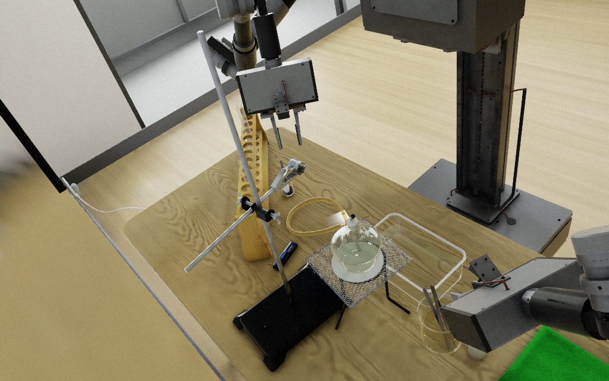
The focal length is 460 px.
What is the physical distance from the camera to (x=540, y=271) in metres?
0.55

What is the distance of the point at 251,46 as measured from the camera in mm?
1014

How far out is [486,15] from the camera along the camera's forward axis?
0.88 m

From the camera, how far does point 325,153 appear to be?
4.495 ft

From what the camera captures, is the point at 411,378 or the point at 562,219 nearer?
the point at 411,378

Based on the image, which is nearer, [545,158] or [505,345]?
[505,345]

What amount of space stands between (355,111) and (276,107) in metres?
2.03

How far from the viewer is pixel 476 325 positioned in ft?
1.65

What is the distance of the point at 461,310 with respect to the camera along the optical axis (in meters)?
0.54

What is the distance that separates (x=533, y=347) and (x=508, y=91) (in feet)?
2.36

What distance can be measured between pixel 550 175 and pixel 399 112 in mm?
952

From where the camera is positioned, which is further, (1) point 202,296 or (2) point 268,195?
(1) point 202,296

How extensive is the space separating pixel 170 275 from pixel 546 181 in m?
1.76

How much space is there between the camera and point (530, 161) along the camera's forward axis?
7.297ft

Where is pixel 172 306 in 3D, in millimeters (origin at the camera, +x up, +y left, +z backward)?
(-514, 582, -2025)

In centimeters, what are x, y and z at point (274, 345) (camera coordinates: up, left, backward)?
(-30.4, 5.9, -90.0)

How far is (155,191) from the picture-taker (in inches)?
106.48
